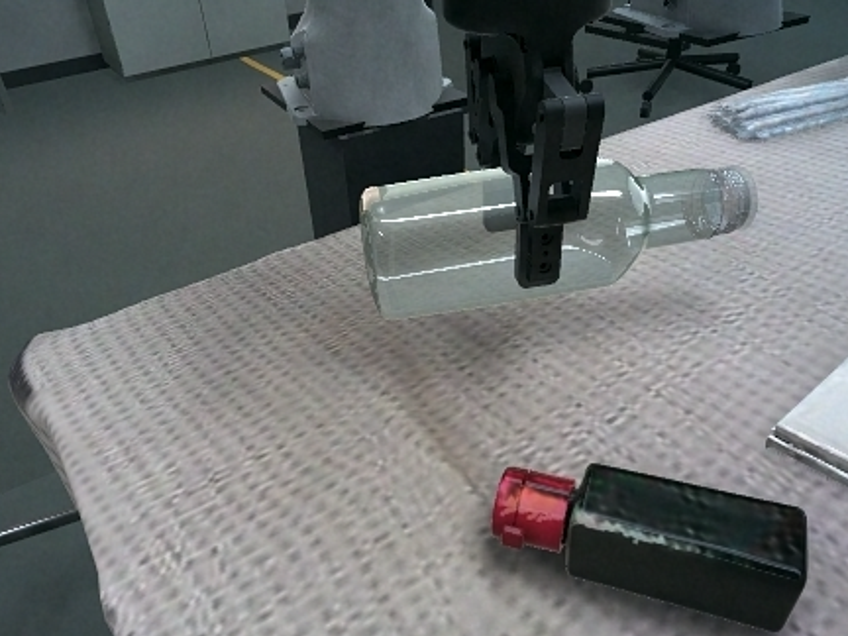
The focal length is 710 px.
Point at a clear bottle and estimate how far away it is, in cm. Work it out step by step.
Position in the image: (407, 228)
Edge pixels: (365, 256), (738, 200)
Size in the image = √((738 - 365)² + (256 - 200)²) = 377 px
Real size ≈ 20.3 cm
Distance from the camera = focal length × real size / size in the image = 710 × 20.3 / 377 = 38.2 cm
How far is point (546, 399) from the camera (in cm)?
36.4
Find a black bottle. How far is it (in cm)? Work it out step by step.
Position in the image: (666, 517)
Edge pixels: (672, 604), (701, 486)
Size in the image = √((701 - 672)² + (604 - 486)²) = 122 px
Real size ≈ 4.4 cm
Distance from the camera = focal length × real size / size in the image = 710 × 4.4 / 122 = 25.6 cm
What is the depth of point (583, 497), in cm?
26.5
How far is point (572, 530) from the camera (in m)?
0.261
